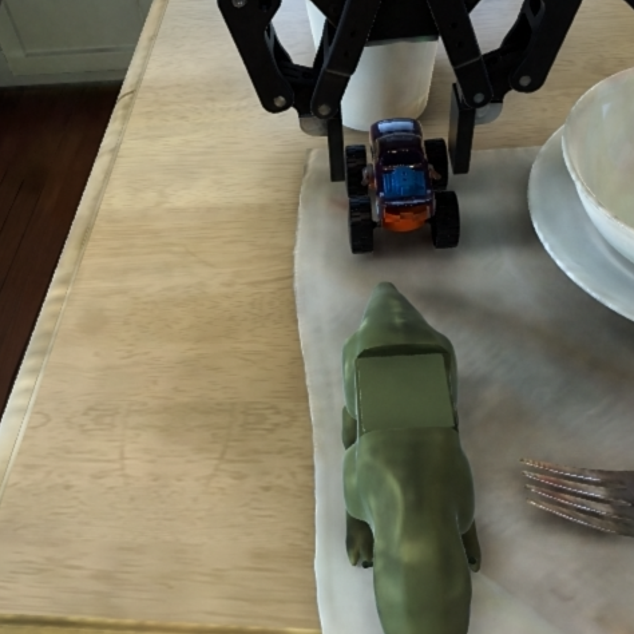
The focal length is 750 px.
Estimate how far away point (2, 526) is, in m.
0.302
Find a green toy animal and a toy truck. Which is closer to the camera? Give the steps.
Green toy animal: pixel (385, 396), depth: about 25.6 cm
Toy truck: pixel (423, 166), depth: about 34.5 cm
Depths: 25.6 < 34.5
Answer: green toy animal
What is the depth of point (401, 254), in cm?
36.9
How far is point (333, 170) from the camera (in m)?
0.349
